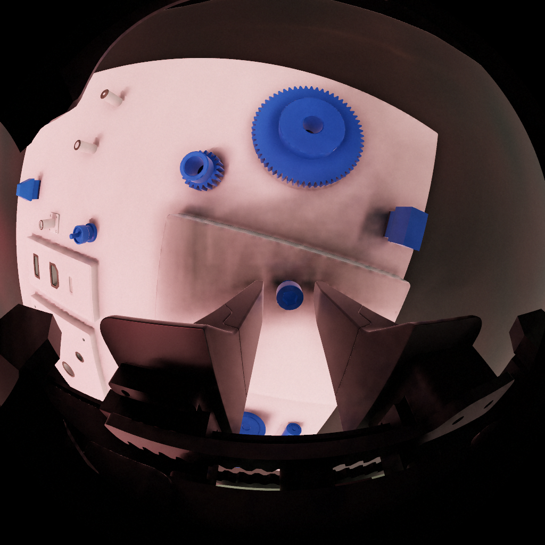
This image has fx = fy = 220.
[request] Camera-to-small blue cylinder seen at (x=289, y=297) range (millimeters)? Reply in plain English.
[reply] The small blue cylinder seen at (x=289, y=297) appears at a camera distance of 107 millimeters.
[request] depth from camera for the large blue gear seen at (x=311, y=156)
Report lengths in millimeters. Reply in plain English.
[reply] The estimated depth of the large blue gear seen at (x=311, y=156) from the camera is 95 millimeters.
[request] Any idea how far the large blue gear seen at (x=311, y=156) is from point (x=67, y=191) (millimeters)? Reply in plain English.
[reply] The segment joining the large blue gear seen at (x=311, y=156) and point (x=67, y=191) has a length of 188 millimeters.
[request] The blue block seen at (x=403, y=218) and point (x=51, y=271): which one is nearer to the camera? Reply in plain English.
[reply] Out of the blue block seen at (x=403, y=218) and point (x=51, y=271), closest to the camera is the blue block seen at (x=403, y=218).
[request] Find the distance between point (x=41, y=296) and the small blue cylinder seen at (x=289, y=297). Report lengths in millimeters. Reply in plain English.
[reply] Between point (x=41, y=296) and the small blue cylinder seen at (x=289, y=297), the distance is 258 millimeters.
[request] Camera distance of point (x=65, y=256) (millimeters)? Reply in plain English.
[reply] Point (x=65, y=256) appears at a camera distance of 117 millimeters.
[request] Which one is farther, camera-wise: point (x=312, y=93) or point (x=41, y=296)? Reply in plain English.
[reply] For point (x=312, y=93) versus point (x=41, y=296), the deeper object is point (x=41, y=296).
